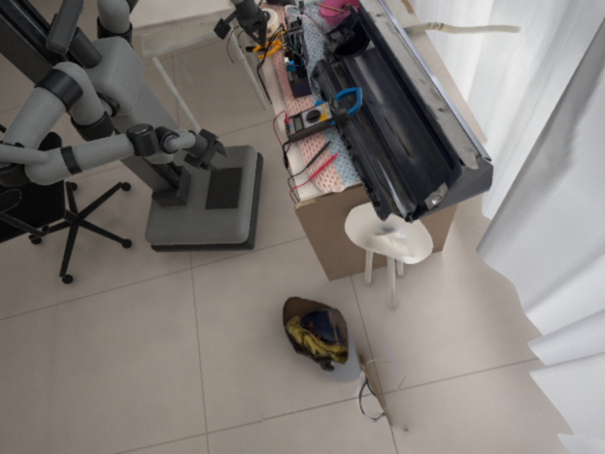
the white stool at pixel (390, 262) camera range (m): 1.19
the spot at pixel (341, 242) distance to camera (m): 1.36
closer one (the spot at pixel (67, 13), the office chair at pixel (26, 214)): spot at pixel (67, 13)
